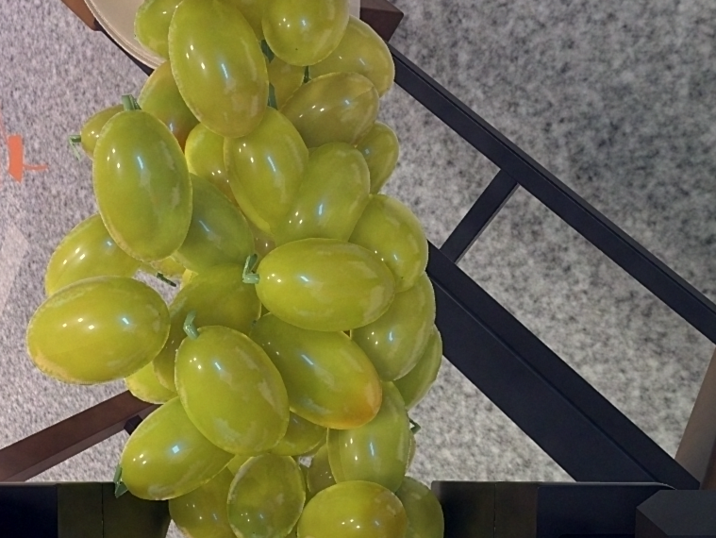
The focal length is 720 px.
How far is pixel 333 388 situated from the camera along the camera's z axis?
0.510 ft

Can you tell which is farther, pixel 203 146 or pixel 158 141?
pixel 203 146

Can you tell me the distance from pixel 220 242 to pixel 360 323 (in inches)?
1.52

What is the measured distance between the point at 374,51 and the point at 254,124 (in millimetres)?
45

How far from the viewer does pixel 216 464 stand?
6.21 inches

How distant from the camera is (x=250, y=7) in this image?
15.8cm

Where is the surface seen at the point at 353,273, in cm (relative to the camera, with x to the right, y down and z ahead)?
(-0.1, 0.1, 14.9)

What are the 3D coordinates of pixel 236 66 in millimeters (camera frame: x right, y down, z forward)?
(-26, -43, 149)

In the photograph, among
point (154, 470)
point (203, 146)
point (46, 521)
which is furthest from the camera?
point (203, 146)

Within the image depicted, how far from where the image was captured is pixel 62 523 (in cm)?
12.9

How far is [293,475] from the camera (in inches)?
6.81

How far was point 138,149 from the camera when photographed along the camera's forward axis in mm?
141

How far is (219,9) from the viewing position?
0.495 feet

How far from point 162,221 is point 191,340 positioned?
2.6 centimetres

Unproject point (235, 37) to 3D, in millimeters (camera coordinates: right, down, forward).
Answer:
(-26, -49, 150)

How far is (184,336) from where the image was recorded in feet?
0.499

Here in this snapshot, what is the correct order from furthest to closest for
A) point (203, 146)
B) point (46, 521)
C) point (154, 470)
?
point (203, 146) → point (154, 470) → point (46, 521)

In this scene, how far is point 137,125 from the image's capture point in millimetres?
143

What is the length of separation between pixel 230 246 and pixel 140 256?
0.077 ft

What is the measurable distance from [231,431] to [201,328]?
0.069 ft

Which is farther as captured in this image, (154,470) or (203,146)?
(203,146)

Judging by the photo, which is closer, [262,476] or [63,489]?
[63,489]

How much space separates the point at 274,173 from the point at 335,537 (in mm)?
81
